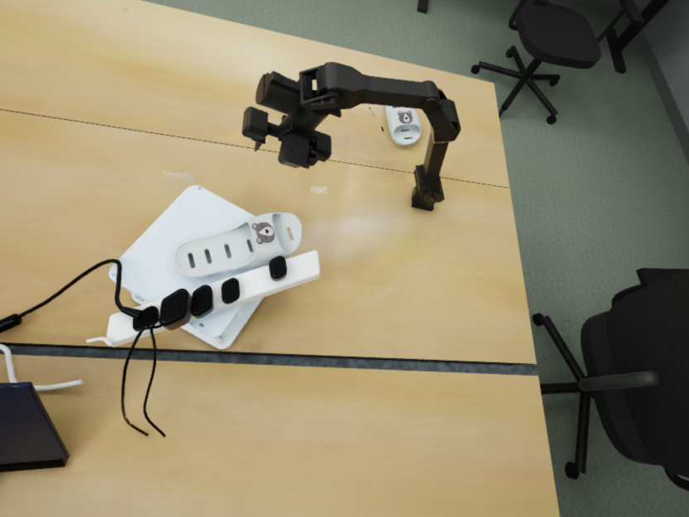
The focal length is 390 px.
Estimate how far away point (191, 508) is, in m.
0.725
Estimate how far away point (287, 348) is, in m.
0.890
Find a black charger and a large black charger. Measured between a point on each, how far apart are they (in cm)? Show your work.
Black charger: pixel (206, 305), depth ≈ 68.8 cm
Large black charger: pixel (174, 306), depth ≈ 65.6 cm
Offset in the image plane ≈ 3.8 cm
Depth offset = 68.8 - 65.6 = 3.2 cm
Straight-line distance = √(offset in the image plane² + depth offset²) = √(3.8² + 3.2²) = 5.0 cm
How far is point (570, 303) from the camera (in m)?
1.965
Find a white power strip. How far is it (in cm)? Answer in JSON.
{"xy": [304, 265], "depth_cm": 79.7}
